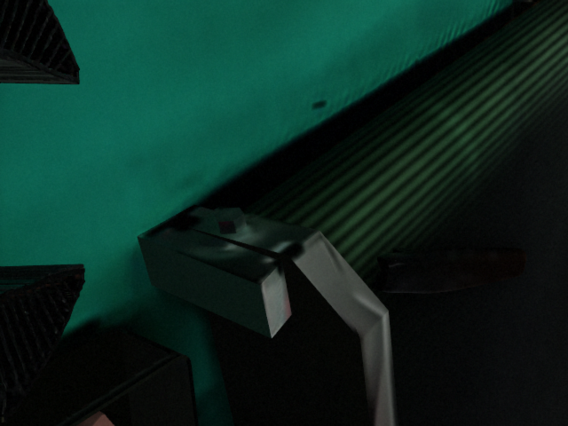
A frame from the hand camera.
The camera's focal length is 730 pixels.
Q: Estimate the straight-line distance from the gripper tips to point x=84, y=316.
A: About 180 millimetres
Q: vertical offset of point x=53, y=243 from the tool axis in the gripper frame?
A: Down by 31 millimetres
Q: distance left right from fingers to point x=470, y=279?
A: Right by 141 millimetres
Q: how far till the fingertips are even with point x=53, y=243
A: About 136 millimetres
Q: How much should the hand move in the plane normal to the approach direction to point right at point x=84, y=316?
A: Left by 56 millimetres, down by 68 millimetres
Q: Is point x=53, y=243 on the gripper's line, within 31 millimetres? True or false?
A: False
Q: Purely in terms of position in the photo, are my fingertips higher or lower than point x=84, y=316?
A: Higher
